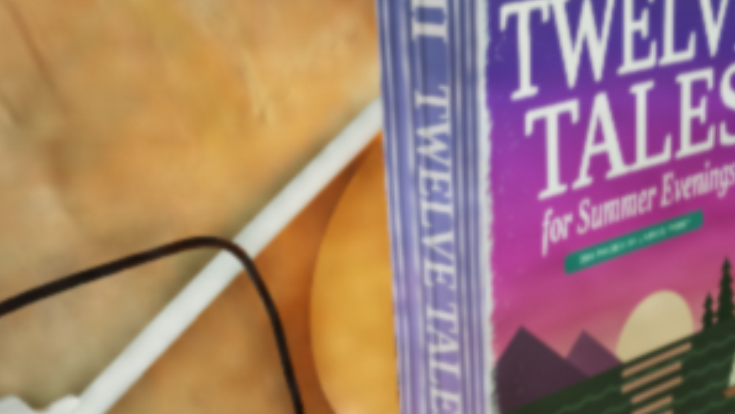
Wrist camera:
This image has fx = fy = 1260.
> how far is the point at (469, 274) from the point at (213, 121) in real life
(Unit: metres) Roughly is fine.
0.08m
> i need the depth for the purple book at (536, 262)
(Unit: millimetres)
272mm
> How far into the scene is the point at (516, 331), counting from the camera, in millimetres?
273mm
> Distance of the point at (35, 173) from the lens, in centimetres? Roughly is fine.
28cm
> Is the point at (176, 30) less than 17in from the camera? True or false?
true
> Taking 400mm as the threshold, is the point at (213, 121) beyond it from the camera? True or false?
false
